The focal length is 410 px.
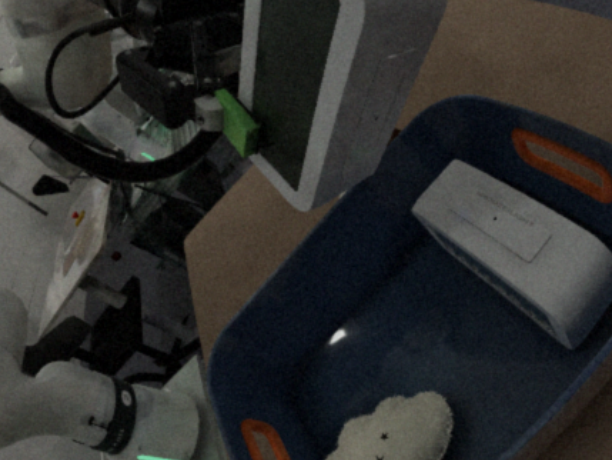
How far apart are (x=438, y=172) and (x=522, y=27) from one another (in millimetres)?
262

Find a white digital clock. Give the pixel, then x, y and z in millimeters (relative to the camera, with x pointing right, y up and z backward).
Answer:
(514,235), at (110, -2, -201)

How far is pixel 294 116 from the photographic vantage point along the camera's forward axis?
18.0cm

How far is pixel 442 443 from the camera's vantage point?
209 millimetres

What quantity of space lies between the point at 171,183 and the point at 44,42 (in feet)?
3.97

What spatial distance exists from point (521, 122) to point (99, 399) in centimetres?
58.5

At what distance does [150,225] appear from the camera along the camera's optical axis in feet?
5.21

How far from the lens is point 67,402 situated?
1.493 feet

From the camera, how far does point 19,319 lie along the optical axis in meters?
0.48

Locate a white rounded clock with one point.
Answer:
[324, 95]

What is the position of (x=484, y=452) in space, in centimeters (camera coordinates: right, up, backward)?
(10.8, -13.4, -21.0)

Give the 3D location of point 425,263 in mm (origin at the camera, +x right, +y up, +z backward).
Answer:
(95, -26, -317)

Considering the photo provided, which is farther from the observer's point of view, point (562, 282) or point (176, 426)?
point (176, 426)

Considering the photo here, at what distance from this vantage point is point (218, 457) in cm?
54.7

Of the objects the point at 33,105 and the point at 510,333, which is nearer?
the point at 510,333

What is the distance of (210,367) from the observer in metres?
0.29

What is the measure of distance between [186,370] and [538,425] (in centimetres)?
68.2

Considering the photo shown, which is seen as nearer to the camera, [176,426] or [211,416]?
[176,426]

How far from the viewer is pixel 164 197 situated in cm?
148.5
